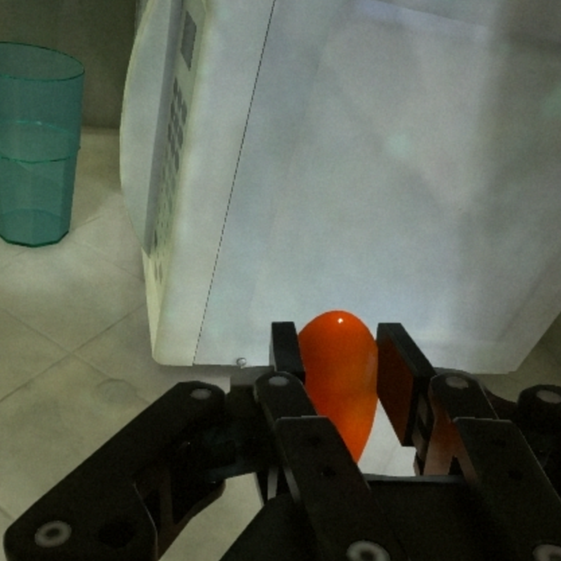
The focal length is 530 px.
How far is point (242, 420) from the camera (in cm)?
12.1
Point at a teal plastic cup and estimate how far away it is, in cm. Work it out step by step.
Position in the image: (24, 139)
Endpoints: (21, 43), (21, 245)
Size in pixels = 245 - 43 = 202 px
Actual size ≈ 15.8 cm
Depth = focal length * actual size / size in pixels = 530 * 15.8 / 202 = 41.5 cm
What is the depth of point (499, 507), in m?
0.081
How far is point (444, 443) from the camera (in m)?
0.110
